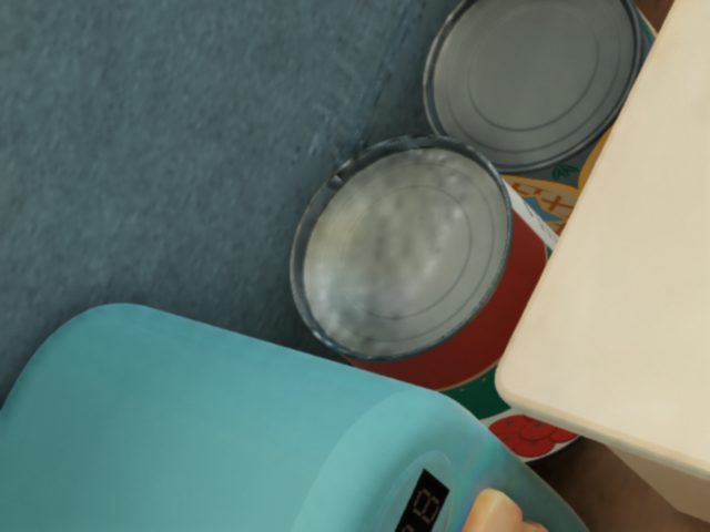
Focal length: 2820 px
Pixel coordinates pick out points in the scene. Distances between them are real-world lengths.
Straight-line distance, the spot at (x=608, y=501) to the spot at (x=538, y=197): 0.084 m.
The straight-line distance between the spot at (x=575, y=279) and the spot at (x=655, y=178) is 0.031 m.
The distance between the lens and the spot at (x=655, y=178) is 0.672 m.
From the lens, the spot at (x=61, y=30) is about 0.674 m away.
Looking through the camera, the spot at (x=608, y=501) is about 0.759 m away.
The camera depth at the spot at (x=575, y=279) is 0.671 m.
